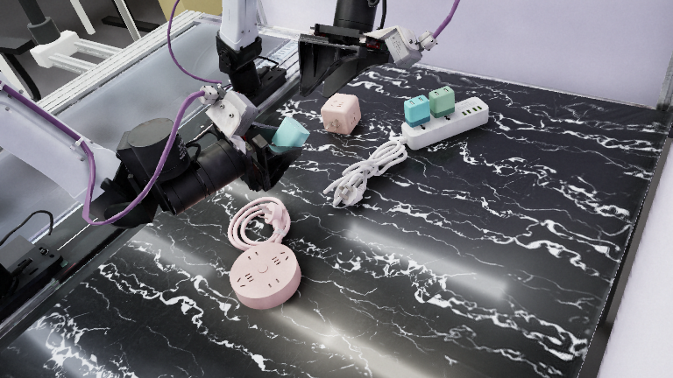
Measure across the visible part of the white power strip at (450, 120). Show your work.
Real span ≈ 17.0 cm
Endpoints: (400, 140), (487, 107)
Span in pixels = √((487 − 400)² + (140 − 107)²) = 93 px
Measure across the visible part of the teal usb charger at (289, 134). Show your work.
Real span ≈ 4.3 cm
Endpoints: (278, 128), (303, 143)
Span in pixels = √((303 − 278)² + (143 − 128)²) = 29 px
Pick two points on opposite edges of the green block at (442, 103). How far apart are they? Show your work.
Real span ≈ 5.3 cm
Endpoints: (442, 87), (442, 117)
Span in pixels = 117 − 87 = 30 px
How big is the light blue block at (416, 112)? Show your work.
Real span ≈ 5.1 cm
Endpoints: (415, 97), (418, 125)
Span in pixels = √((418 − 415)² + (125 − 97)²) = 28 px
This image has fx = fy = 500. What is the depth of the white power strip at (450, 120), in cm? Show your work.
Depth = focal length × real span / span in pixels = 500 × 17.0 / 93 = 91.4 cm
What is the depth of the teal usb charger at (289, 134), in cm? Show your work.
Depth = focal length × real span / span in pixels = 500 × 4.3 / 29 = 74.1 cm
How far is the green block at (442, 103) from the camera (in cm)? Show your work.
Depth = focal length × real span / span in pixels = 500 × 5.3 / 30 = 88.3 cm
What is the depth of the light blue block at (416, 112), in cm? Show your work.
Depth = focal length × real span / span in pixels = 500 × 5.1 / 28 = 91.1 cm
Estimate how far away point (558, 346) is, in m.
0.606
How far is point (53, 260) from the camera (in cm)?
83.5
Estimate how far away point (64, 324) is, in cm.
76.6
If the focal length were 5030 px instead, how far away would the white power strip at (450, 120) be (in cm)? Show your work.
Depth = focal length × real span / span in pixels = 5030 × 17.0 / 93 = 919.5 cm
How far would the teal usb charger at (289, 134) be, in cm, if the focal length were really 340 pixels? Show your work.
Depth = focal length × real span / span in pixels = 340 × 4.3 / 29 = 50.4 cm
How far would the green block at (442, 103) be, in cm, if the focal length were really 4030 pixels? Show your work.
Depth = focal length × real span / span in pixels = 4030 × 5.3 / 30 = 712.0 cm
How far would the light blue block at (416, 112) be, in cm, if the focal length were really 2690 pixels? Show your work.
Depth = focal length × real span / span in pixels = 2690 × 5.1 / 28 = 490.0 cm
